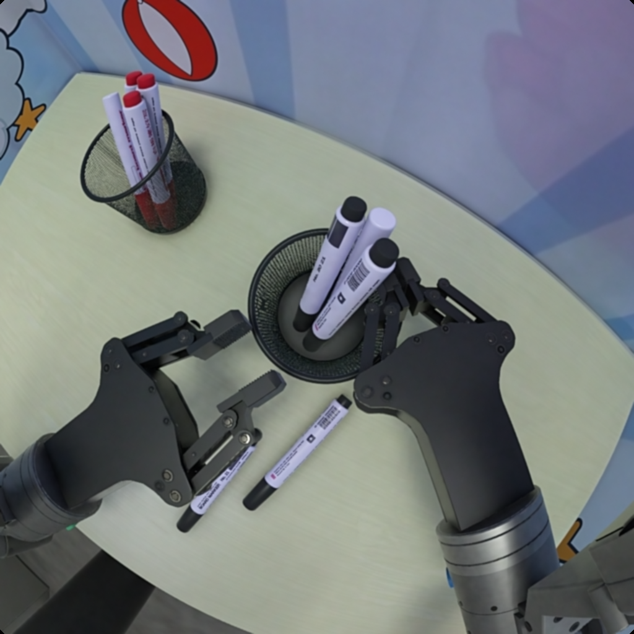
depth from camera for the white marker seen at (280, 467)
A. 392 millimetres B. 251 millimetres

B. 251 millimetres

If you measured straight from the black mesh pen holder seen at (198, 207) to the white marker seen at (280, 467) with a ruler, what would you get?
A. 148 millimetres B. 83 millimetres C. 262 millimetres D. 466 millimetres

C. 262 millimetres

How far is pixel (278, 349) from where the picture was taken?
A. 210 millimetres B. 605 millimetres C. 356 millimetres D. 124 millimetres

A. 210 millimetres

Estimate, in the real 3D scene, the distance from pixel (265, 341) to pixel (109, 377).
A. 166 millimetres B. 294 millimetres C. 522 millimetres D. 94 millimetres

D. 94 millimetres

